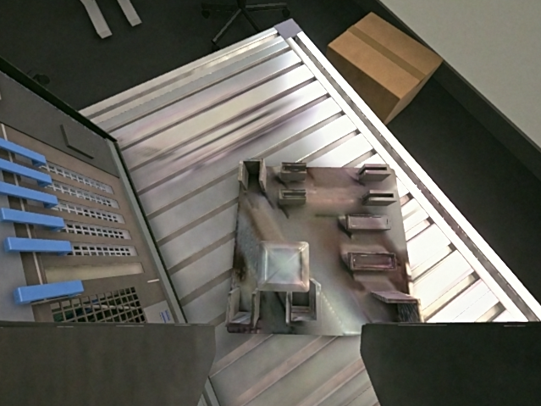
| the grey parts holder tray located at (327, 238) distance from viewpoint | 26.2 cm |
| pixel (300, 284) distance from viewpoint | 11.7 cm |
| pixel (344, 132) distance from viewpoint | 30.3 cm |
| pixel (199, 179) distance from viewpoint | 30.1 cm |
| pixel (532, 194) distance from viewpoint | 99.7 cm |
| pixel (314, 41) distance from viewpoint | 137.1 cm |
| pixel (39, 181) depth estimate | 17.5 cm |
